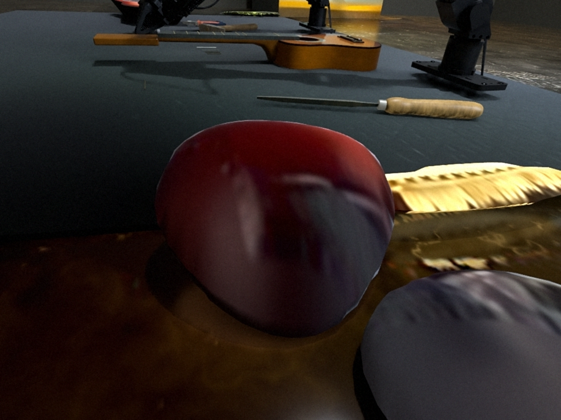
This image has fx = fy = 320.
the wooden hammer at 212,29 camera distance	1045 mm.
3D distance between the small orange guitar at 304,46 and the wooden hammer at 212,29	520 mm.
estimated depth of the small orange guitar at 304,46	673 mm.
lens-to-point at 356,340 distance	180 mm.
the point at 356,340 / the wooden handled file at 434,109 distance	414 mm.
